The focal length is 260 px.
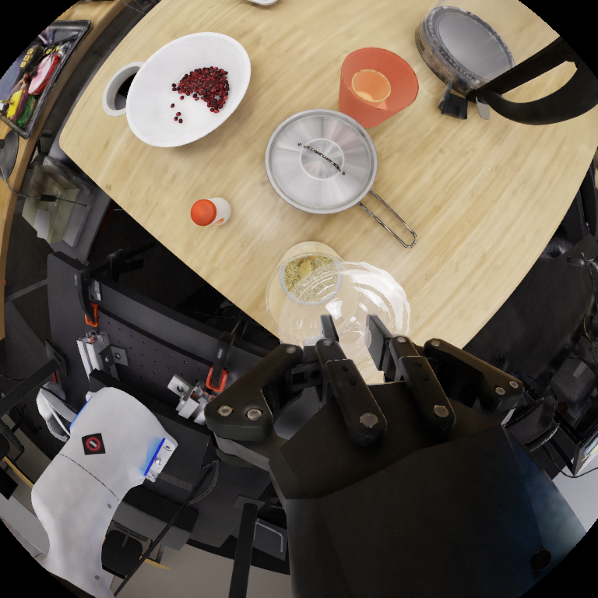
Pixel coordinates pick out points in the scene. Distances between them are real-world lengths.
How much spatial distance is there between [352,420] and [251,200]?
27.2 cm

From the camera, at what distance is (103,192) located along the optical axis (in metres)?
0.892

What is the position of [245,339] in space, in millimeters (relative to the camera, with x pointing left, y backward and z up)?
(255, -1193, -192)

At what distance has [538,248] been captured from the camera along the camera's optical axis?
287 mm

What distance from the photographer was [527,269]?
0.300 meters

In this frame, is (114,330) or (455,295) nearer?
(455,295)

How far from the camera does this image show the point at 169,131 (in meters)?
0.237

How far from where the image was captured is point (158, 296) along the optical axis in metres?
1.126

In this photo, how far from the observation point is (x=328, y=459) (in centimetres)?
6.2

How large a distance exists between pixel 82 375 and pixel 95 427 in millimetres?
261

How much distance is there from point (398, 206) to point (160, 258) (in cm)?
109.8

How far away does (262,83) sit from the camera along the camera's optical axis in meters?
0.230

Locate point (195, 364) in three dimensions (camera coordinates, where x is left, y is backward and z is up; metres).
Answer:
(0.155, -0.354, -0.099)

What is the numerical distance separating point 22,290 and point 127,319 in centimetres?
92.8

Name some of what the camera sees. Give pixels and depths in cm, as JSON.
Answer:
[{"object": "clear container", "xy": [275, 290], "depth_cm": 26.6}, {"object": "white bowl", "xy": [145, 121], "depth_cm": 21.7}, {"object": "silver pan lid", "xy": [298, 151], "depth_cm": 23.7}]

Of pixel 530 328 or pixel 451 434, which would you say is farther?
pixel 530 328

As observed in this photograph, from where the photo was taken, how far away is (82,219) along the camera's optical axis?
905 mm

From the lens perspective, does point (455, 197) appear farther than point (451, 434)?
Yes
